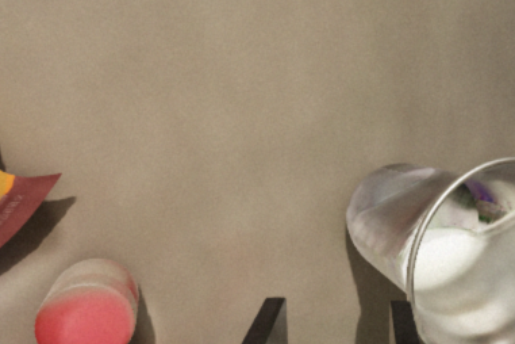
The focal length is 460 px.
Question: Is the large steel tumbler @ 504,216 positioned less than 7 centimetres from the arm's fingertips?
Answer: nope

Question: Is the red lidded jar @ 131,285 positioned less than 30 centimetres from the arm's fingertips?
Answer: yep

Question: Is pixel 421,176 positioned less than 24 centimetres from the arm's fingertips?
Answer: yep

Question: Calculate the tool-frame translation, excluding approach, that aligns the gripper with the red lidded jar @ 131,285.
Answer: 14.0 centimetres left, then 3.8 centimetres down

